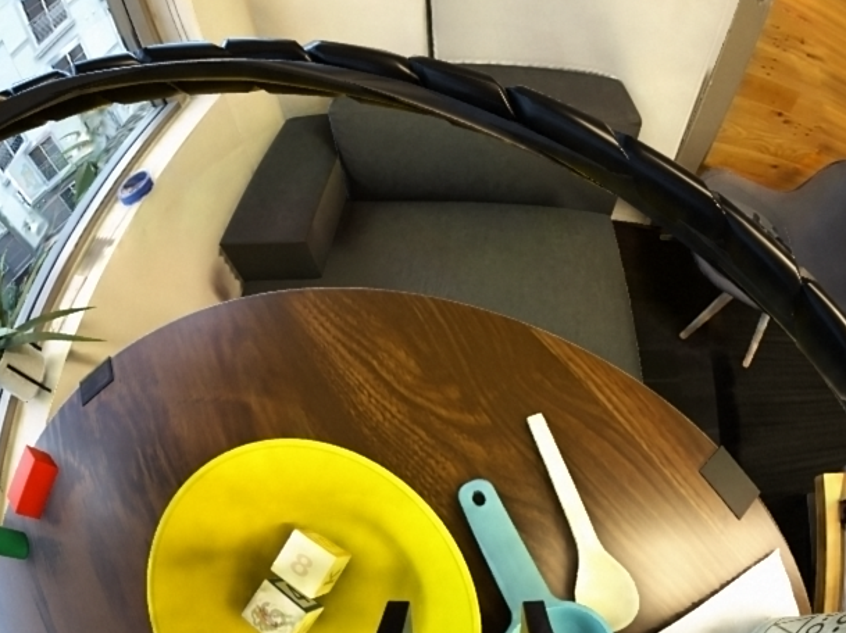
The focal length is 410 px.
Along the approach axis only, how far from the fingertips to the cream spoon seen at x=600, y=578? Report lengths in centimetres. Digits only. 9.8
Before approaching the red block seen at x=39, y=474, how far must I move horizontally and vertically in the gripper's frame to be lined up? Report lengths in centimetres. left: 37.5 / down: 2.3
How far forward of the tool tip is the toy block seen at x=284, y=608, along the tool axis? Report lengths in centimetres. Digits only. 6.2
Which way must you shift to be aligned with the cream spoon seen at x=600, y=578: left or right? right
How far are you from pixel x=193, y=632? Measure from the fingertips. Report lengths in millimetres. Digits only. 170
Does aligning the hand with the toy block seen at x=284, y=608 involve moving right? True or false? false
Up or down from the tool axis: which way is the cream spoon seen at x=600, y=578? down
